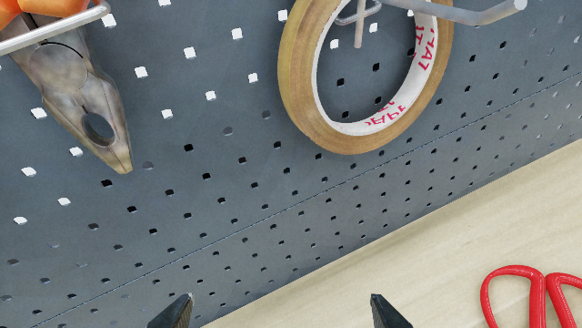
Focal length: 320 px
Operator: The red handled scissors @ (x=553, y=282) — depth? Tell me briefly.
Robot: 0.253 m.
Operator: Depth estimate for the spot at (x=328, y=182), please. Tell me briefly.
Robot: Looks like 0.249 m.
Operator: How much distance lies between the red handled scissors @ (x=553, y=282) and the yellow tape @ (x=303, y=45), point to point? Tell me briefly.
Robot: About 0.272 m apart.
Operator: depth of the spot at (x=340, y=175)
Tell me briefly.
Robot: 0.249 m or so.
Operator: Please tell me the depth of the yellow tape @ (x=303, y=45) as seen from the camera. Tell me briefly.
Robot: Roughly 0.146 m from the viewpoint.
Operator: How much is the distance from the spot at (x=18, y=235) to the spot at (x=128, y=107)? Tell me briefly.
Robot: The distance is about 0.104 m.
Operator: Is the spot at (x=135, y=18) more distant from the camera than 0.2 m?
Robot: no
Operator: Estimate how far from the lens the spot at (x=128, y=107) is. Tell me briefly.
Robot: The depth is 0.161 m.
